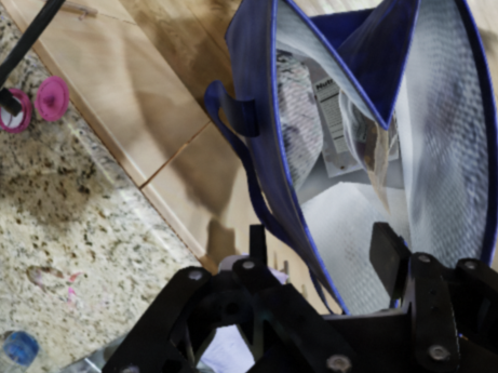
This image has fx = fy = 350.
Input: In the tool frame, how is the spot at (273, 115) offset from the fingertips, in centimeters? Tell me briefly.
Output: You'd move 2.0 centimetres left, 5.6 centimetres up and 3.9 centimetres forward.
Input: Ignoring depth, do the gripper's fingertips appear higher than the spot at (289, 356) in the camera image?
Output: Yes.
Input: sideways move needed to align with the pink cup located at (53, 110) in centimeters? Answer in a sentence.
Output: The TCP must translate sideways to align with the pink cup located at (53, 110), by 25.8 centimetres left.
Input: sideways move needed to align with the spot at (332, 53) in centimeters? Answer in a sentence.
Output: The TCP must translate sideways to align with the spot at (332, 53), by 1.4 centimetres right.
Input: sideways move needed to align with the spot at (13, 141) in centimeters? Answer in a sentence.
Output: The TCP must translate sideways to align with the spot at (13, 141), by 32.9 centimetres left.
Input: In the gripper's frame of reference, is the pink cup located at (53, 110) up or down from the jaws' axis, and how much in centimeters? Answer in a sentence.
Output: Seen from the wrist camera, the pink cup located at (53, 110) sits off the gripper axis vertically, at 6.0 centimetres up.
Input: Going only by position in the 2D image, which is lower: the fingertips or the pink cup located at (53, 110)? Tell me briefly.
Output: The fingertips are lower in the 2D image.
